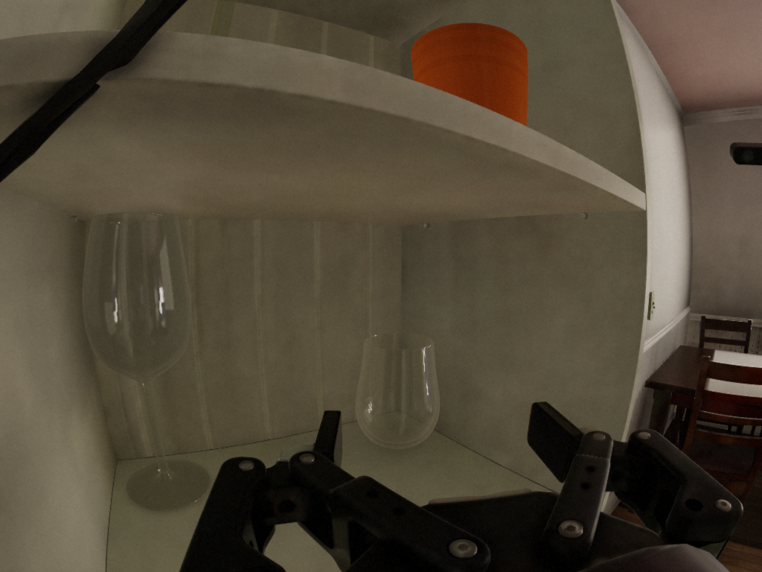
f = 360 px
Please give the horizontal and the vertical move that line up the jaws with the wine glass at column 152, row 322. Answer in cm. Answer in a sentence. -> You'd go 17.7 centimetres left and 3.2 centimetres up.
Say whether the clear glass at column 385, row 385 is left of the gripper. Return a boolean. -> True
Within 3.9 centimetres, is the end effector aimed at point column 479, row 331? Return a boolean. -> False
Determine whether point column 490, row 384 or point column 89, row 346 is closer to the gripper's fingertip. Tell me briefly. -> point column 490, row 384
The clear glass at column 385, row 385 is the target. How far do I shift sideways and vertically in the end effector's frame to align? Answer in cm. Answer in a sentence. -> Go 1.4 centimetres left and 4.7 centimetres down.
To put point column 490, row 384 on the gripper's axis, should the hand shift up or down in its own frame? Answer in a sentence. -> It's down.
